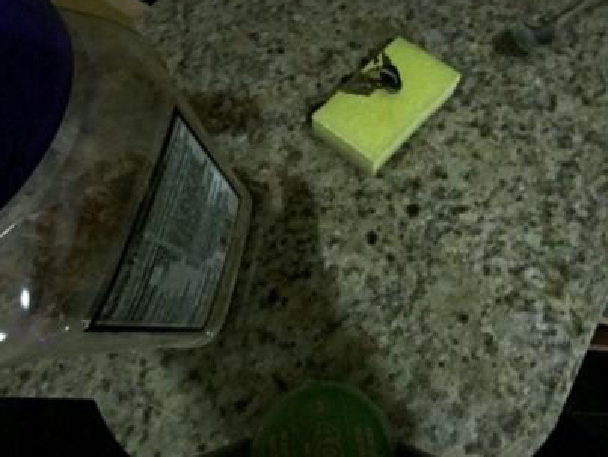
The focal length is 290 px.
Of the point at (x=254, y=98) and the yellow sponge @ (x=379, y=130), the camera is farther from the point at (x=254, y=98).
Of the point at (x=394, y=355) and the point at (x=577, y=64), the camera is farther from the point at (x=577, y=64).
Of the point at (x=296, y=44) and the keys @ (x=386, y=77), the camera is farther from the point at (x=296, y=44).
